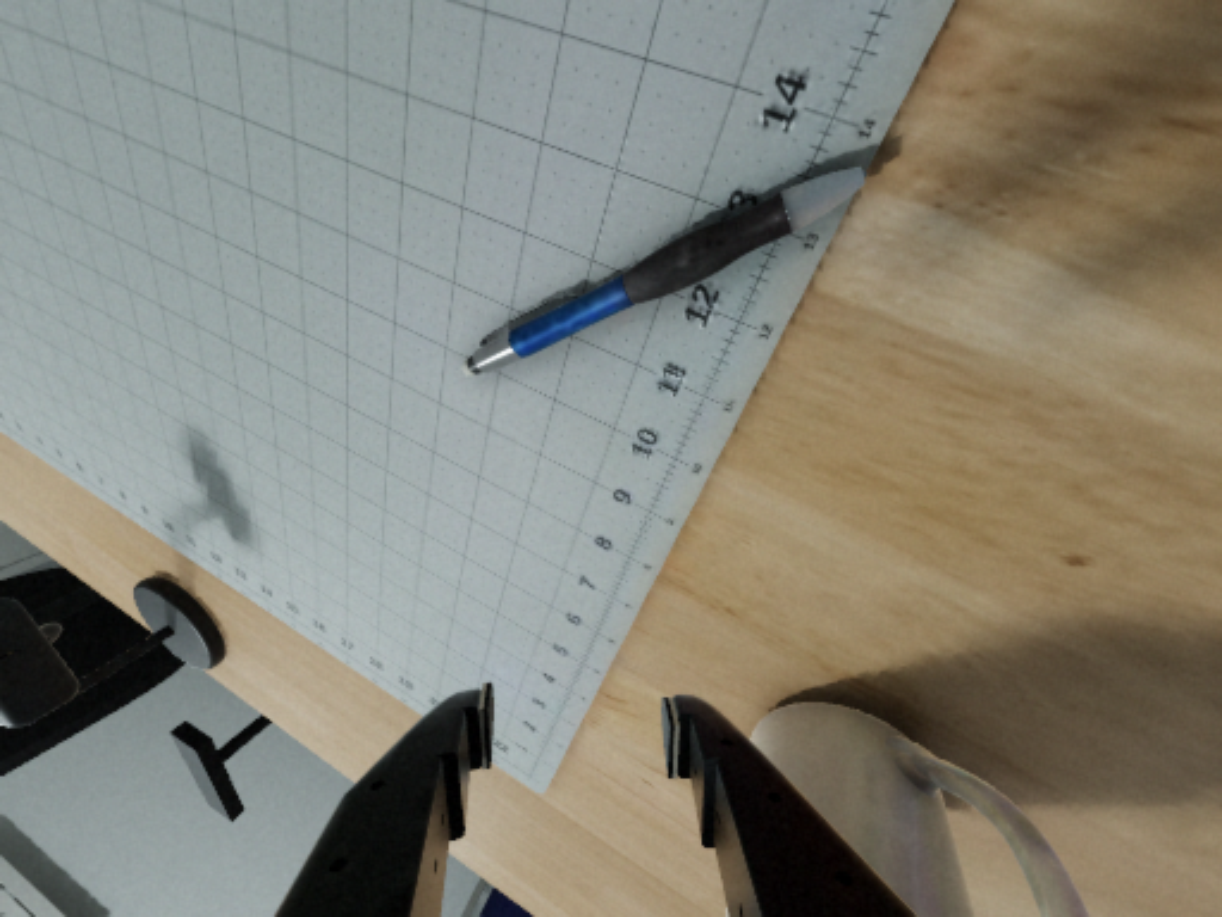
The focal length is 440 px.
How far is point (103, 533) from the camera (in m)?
0.405
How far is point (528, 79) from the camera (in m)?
0.129
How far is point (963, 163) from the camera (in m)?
0.104
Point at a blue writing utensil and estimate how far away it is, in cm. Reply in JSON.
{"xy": [679, 268], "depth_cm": 12.1}
